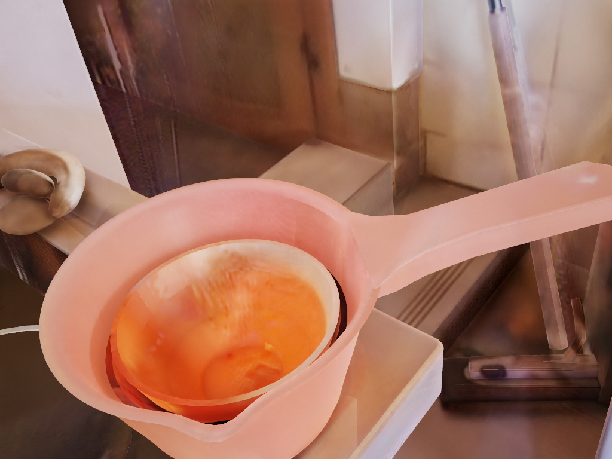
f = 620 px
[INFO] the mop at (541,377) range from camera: 1.162 m.
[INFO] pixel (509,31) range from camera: 1.047 m.
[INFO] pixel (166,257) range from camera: 0.347 m.
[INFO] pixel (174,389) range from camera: 0.310 m.
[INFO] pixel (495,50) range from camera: 1.057 m.
